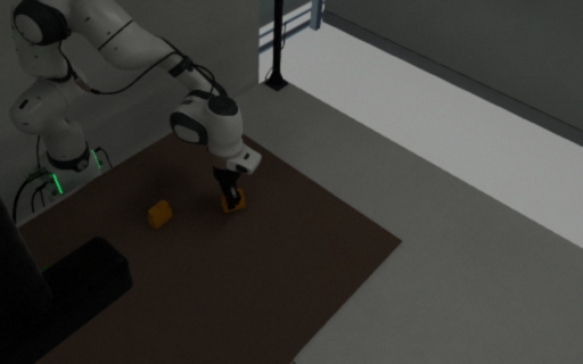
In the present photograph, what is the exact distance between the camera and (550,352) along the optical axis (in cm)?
125.0

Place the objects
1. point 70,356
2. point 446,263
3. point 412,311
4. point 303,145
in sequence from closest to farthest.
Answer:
point 70,356 < point 412,311 < point 446,263 < point 303,145

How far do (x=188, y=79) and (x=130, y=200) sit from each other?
1.372 ft

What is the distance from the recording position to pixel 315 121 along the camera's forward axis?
179.4 cm

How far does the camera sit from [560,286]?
1.380 metres

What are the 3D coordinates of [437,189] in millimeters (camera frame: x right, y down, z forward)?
(447, 23, 1600)

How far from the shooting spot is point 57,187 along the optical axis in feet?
5.449

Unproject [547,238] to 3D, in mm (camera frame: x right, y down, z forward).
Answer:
(727, 160, 1490)

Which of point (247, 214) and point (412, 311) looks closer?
point (412, 311)

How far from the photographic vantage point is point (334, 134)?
1.750m

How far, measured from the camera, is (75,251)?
0.279 metres

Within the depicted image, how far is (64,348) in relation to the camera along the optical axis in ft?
3.912

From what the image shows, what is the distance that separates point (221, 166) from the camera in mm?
1315

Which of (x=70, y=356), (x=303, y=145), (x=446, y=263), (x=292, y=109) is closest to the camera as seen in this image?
(x=70, y=356)

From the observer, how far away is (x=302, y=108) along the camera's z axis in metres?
1.837

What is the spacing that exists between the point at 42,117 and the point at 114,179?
0.272 m

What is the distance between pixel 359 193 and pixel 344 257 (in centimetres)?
24.3

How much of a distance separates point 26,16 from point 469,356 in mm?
1254

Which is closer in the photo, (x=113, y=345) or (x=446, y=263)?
(x=113, y=345)

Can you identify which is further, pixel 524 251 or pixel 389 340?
pixel 524 251

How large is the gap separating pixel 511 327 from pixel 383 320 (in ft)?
1.044

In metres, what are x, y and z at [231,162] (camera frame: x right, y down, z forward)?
(-0.148, -0.049, 1.298)

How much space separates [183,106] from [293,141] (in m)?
0.528
